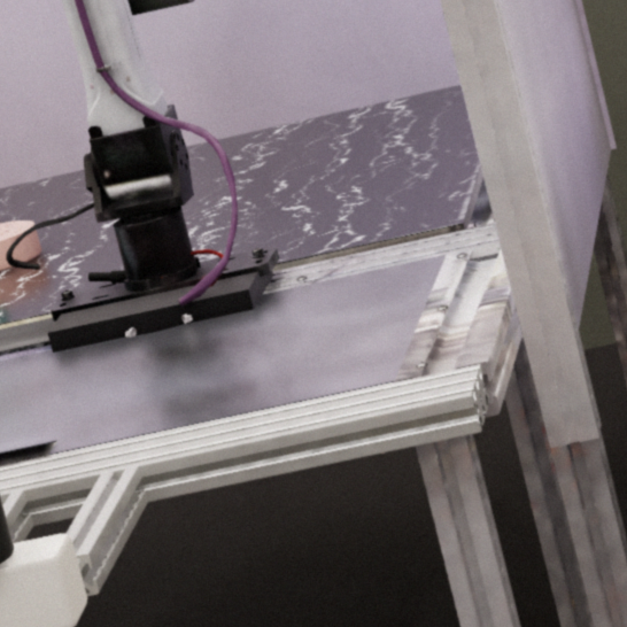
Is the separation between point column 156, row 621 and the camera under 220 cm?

No

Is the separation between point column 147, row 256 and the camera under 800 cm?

Yes

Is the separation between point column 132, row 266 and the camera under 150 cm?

No

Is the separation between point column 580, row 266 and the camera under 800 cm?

Yes

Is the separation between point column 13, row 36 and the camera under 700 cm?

Yes

